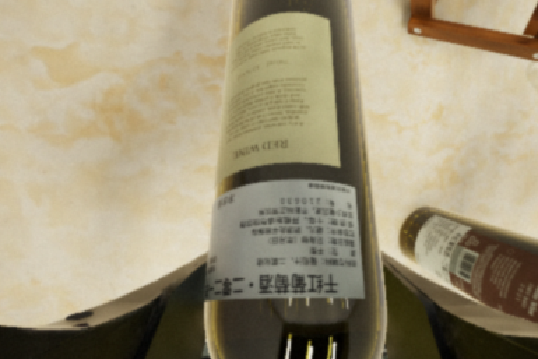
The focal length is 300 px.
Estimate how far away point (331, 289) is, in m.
0.095
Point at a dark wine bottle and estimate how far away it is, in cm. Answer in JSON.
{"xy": [312, 137], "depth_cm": 11.4}
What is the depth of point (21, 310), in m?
0.251
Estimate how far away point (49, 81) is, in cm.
22.1
